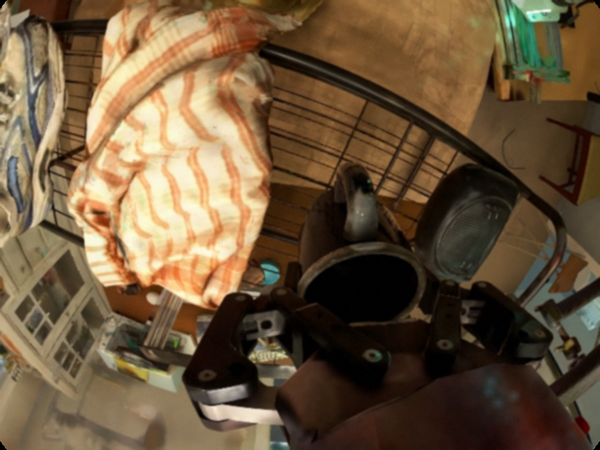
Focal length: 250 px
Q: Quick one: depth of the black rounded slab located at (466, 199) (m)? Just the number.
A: 0.195
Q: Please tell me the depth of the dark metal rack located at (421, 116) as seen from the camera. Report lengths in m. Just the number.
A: 0.191
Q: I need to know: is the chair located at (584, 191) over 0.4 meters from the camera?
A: yes
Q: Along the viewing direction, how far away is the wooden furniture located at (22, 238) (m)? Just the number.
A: 0.940
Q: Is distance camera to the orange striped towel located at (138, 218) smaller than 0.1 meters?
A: no
